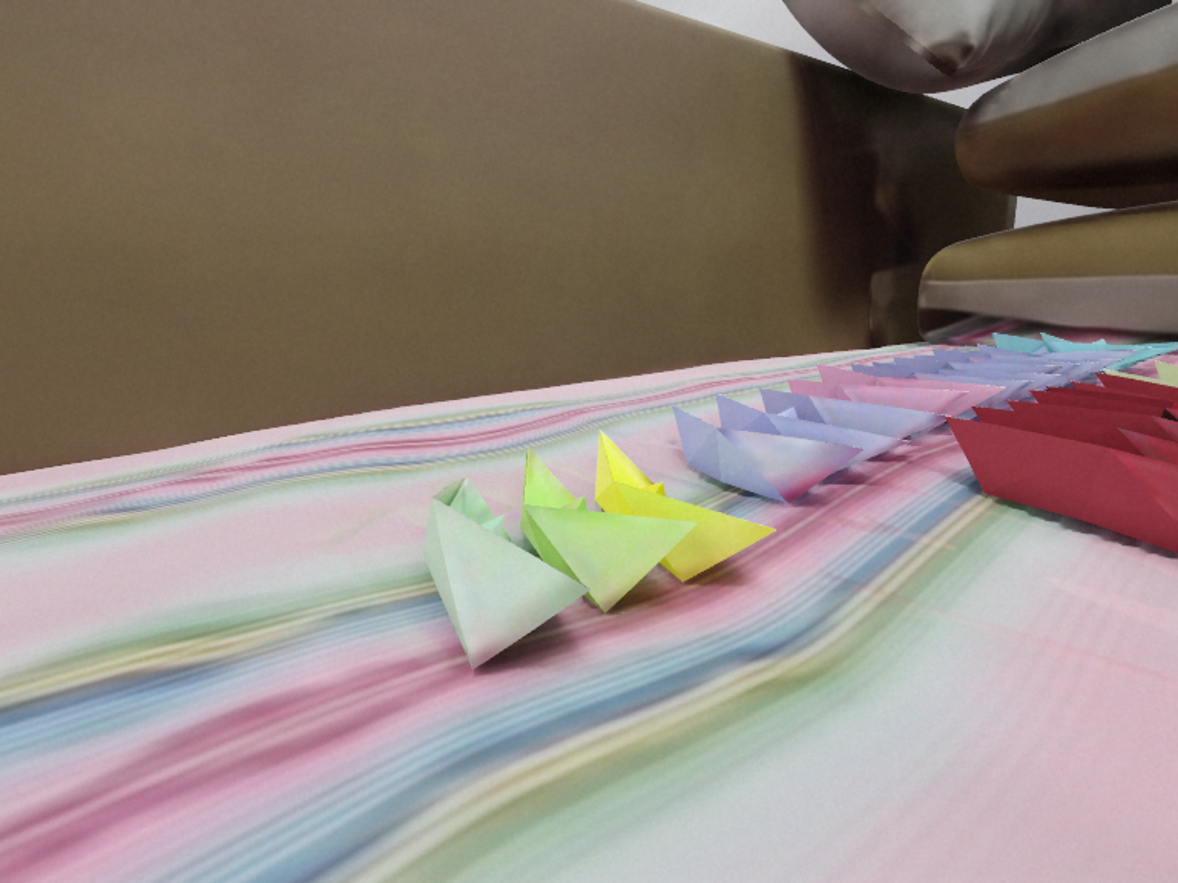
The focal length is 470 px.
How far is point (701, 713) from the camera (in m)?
0.092
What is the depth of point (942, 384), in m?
0.227
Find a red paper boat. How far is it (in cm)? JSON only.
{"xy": [1095, 475], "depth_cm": 13.7}
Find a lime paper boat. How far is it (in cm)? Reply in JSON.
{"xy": [629, 555], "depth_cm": 11.7}
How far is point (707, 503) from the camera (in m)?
0.179
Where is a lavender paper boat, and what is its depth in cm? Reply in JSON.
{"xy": [783, 480], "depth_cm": 17.0}
